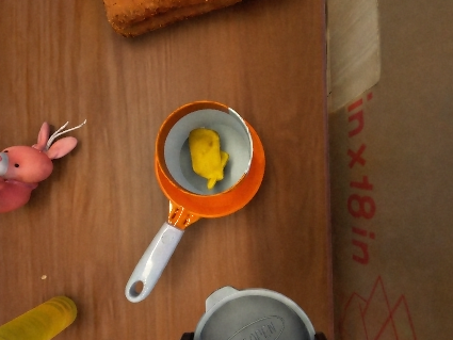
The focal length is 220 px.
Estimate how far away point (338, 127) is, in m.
0.24
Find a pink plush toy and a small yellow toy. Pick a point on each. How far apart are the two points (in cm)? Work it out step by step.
Pink plush toy: at (7, 185), depth ≈ 17.6 cm
Small yellow toy: at (204, 138), depth ≈ 18.1 cm
Difference in the image plane ≈ 16.2 cm
Depth difference = 18.1 - 17.6 = 0.5 cm
Distance = √(difference in the image plane² + depth difference²) = √(16.2² + 0.5²) = 16.2 cm
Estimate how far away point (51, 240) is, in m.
0.20
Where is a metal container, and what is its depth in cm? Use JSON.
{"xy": [240, 328], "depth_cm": 12.1}
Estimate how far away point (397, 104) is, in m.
0.17
